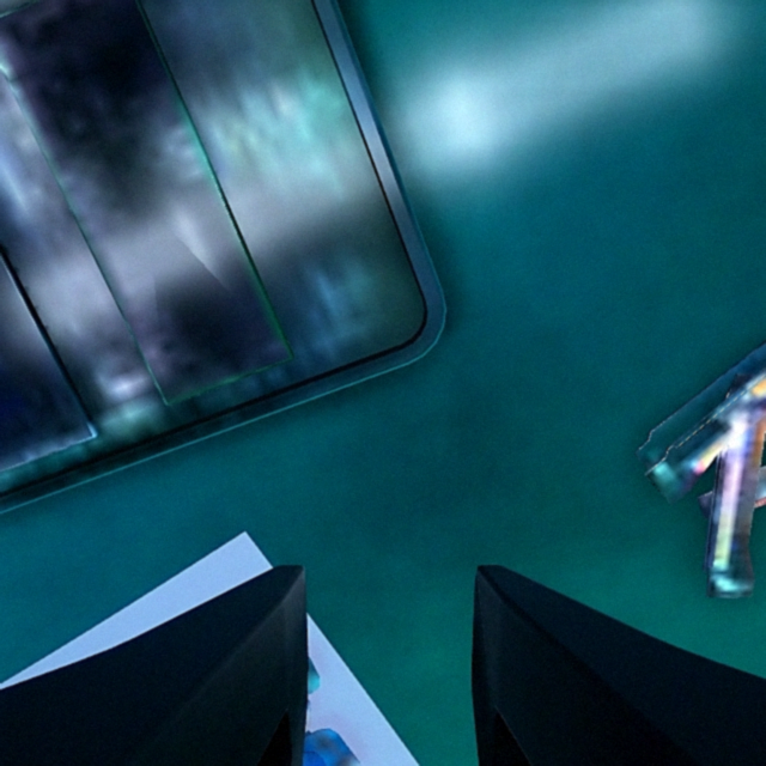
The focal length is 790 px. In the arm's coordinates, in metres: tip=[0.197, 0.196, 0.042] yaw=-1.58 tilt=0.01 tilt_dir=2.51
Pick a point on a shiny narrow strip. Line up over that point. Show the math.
Shiny narrow strip: pixel (730, 561)
Spot straight below the gripper: (389, 453)
Offset right in the picture ≈ 0.054 m
Offset up in the picture ≈ -0.017 m
Picture right, in the arm's axes = (cos(yaw), sin(yaw)) = (cos(-1.58), sin(-1.58)) = (-0.009, -1.000)
Picture up, in the arm's axes = (-sin(yaw), cos(yaw)) = (1.000, -0.009)
Move = offset right × picture right + offset up × picture up = 0.054 × (-0.009, -1.000) + (-0.017) × (1.000, -0.009) = (-0.017, -0.054) m
Target = tip + move = (0.197, 0.196) + (-0.017, -0.054) = (0.180, 0.142) m
Length of the move = √((-0.017)² + (-0.054)²) = 0.057 m
Lined up before the move (within 0.02 m)? 0.057 ≥ 0.02, so no
